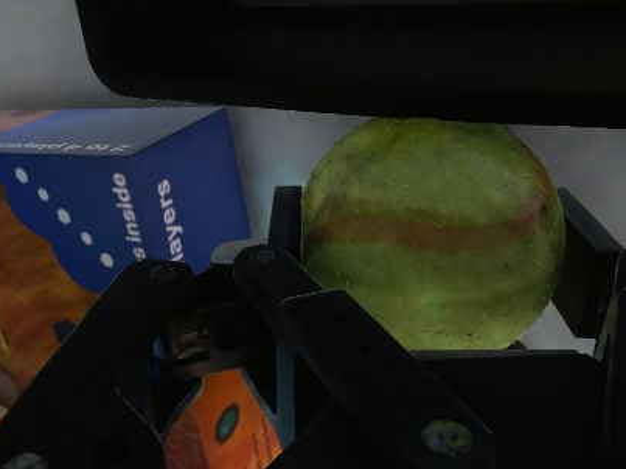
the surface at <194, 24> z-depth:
19.3 cm
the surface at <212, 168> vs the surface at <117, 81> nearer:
the surface at <117, 81>
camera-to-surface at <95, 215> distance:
19.2 cm
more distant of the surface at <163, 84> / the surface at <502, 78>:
the surface at <163, 84>
